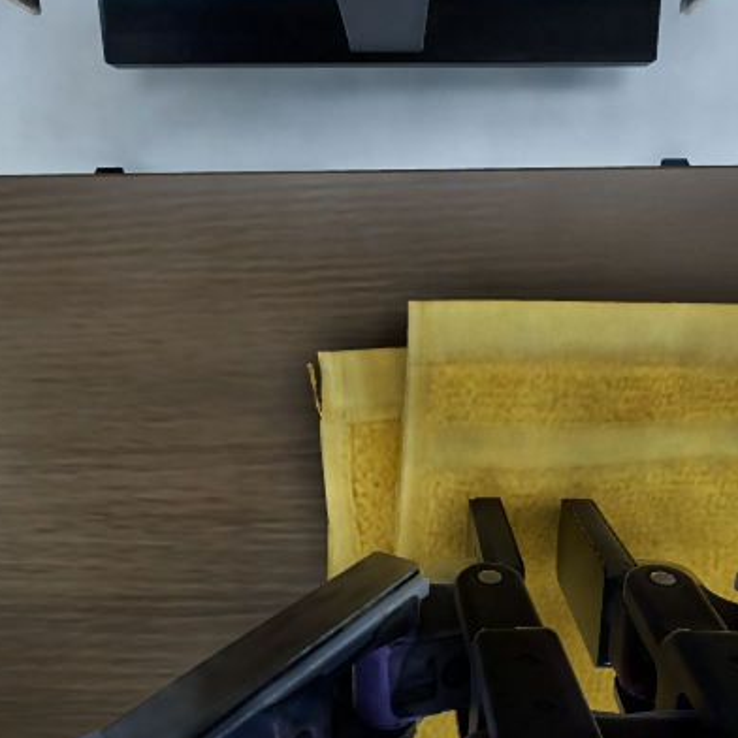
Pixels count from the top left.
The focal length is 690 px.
Along the camera's viewing axis, the spot at pixel 258,417 is 6.8 inches out.
The distance between the lens and the spot at pixel 499,703 is 3.1 inches.
The spot at pixel 680,159 and the spot at pixel 398,192 sit about 30.1 inches from each other.
The camera is separated from the spot at pixel 680,159 by 31.6 inches.
The camera sees the spot at pixel 646,313 at a depth of 5.8 inches.
Along the camera's viewing axis, the spot at pixel 533,433 is 6.2 inches out.
